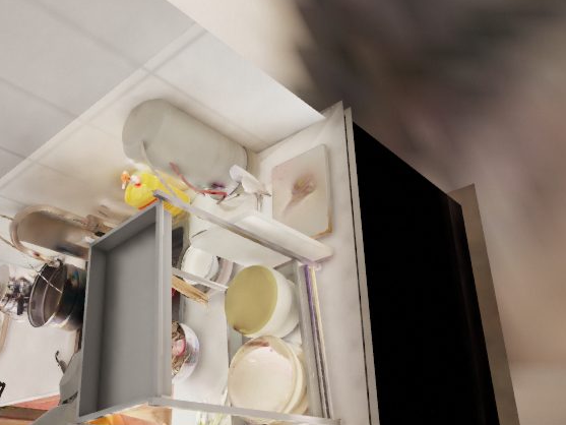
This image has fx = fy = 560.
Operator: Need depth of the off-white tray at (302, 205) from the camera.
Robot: Maybe 1.49 m.
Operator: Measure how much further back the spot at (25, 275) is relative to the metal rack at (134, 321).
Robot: Around 1.13 m deeper.
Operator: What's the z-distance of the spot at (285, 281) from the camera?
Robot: It's roughly 1.29 m from the lens.
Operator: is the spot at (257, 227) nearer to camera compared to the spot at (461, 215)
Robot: Yes.
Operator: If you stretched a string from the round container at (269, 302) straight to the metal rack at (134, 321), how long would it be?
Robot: Approximately 0.32 m.
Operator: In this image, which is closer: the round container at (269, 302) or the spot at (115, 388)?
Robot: Closer: the spot at (115, 388)
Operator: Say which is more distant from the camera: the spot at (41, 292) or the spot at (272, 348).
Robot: It's the spot at (41, 292).
